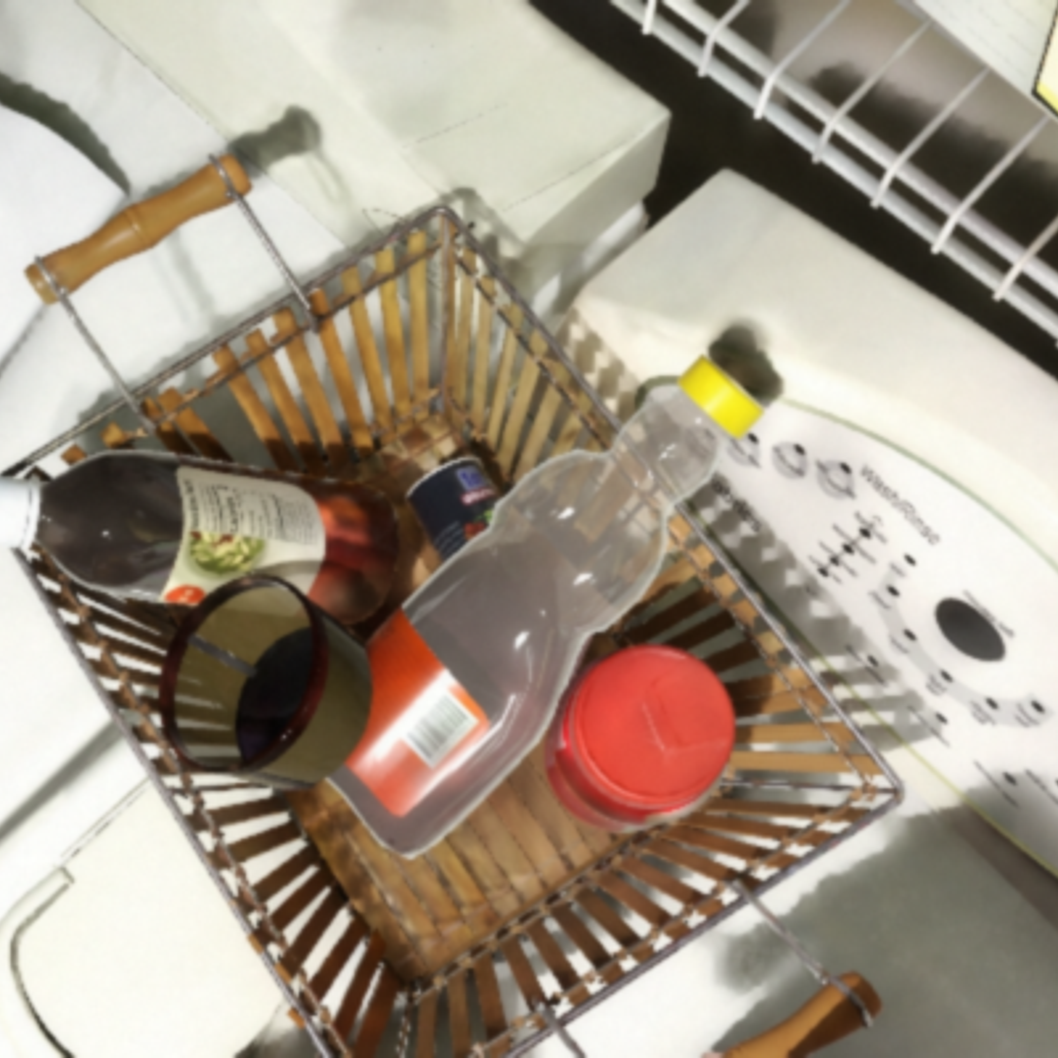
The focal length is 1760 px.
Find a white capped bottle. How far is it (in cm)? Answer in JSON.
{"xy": [154, 548], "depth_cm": 75.6}
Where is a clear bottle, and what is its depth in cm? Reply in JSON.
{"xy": [593, 538], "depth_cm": 71.9}
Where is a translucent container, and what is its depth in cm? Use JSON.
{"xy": [257, 633], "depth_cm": 80.0}
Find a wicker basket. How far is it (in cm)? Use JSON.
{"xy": [408, 913], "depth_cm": 79.7}
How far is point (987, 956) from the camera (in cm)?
78.8
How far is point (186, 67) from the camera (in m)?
0.941
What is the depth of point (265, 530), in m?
0.772
